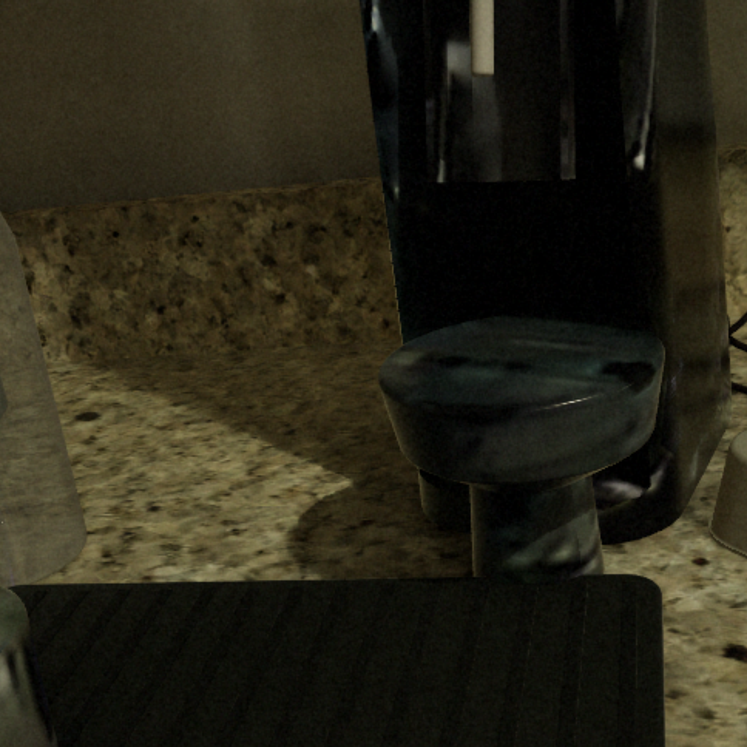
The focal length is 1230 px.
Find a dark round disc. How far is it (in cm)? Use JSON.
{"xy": [508, 426], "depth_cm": 42.4}
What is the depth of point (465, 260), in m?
0.561
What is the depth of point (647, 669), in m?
0.422
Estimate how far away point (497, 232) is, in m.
0.563
